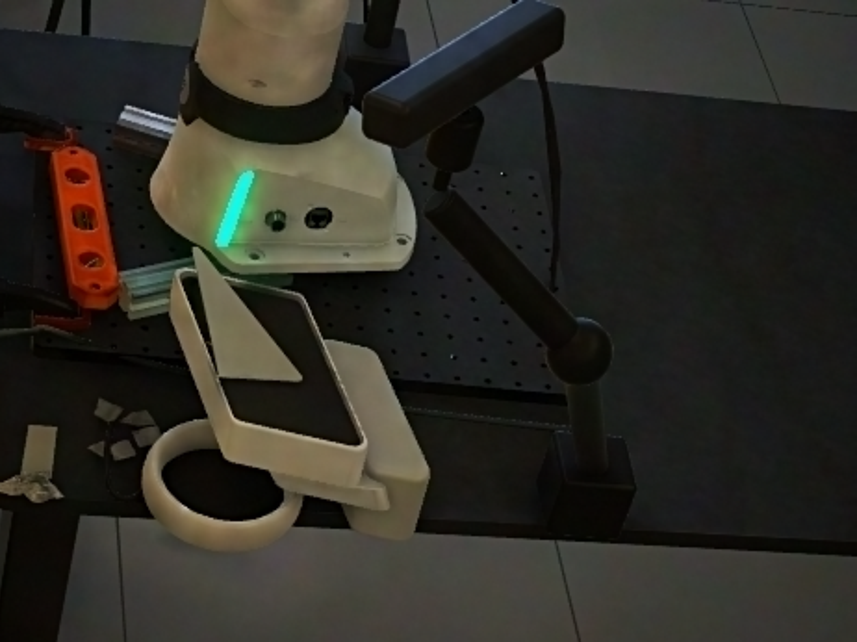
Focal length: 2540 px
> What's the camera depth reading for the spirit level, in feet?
6.7 ft.
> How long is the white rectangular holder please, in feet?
0.7 ft.
